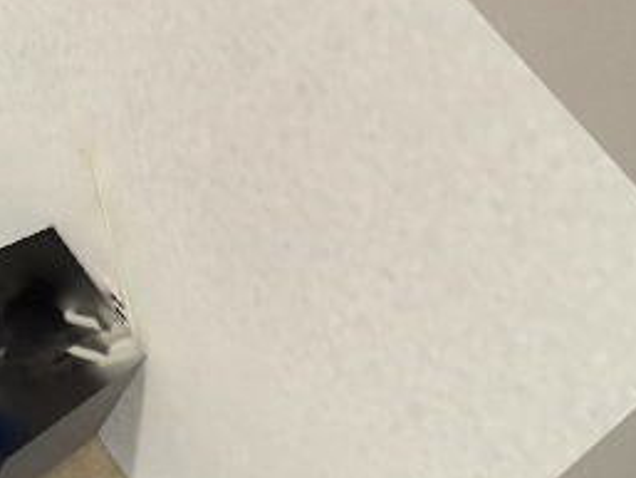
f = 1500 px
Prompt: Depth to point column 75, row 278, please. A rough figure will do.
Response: 2.9 m

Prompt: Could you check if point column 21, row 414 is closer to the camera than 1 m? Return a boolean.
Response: false

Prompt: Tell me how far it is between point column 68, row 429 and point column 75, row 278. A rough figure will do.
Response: 0.3 m

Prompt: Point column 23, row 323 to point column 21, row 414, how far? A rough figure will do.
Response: 0.2 m

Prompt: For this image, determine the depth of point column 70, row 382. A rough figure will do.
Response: 2.7 m

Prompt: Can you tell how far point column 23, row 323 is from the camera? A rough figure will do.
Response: 2.8 m

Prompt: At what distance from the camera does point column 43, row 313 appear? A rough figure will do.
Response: 2.8 m

